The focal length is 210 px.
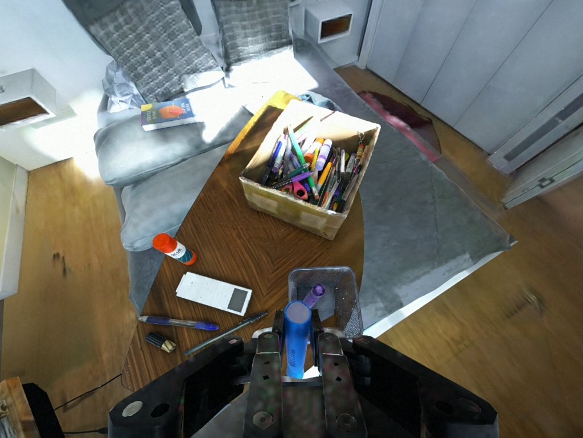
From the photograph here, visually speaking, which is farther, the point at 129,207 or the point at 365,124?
the point at 129,207

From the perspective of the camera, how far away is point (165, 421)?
69 millimetres

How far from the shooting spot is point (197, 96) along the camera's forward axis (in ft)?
4.59

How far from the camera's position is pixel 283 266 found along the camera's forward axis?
416 mm

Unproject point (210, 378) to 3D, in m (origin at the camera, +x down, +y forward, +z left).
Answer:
(0.078, 0.104, 0.040)

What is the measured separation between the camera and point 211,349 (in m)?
0.11

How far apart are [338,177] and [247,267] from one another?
0.26 metres

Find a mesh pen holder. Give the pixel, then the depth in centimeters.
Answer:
(327,302), 38.6 centimeters

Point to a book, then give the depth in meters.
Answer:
(151, 118), 0.875 meters

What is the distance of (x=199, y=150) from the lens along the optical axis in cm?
94.9

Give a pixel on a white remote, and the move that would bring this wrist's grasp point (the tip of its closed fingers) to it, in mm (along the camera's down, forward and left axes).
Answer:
[207,292], offset (51, 215, 155)

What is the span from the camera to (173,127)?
2.924ft

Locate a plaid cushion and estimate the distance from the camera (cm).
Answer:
(131, 32), 113.6 cm

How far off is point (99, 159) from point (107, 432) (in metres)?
1.29

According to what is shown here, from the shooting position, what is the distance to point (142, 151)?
816 mm

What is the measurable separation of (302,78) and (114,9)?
1.07 metres

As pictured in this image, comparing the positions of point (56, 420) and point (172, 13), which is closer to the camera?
point (56, 420)

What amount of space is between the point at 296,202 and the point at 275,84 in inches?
54.17

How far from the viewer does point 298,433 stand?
6.7 cm

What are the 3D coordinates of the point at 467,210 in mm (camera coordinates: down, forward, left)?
(-38, 969, -803)

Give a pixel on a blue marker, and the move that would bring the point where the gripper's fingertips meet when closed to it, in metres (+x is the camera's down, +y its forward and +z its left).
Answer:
(297, 352), offset (0.026, 0.004, 0.000)

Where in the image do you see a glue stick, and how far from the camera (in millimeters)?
[179,254], 364 millimeters

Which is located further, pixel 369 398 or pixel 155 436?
pixel 369 398
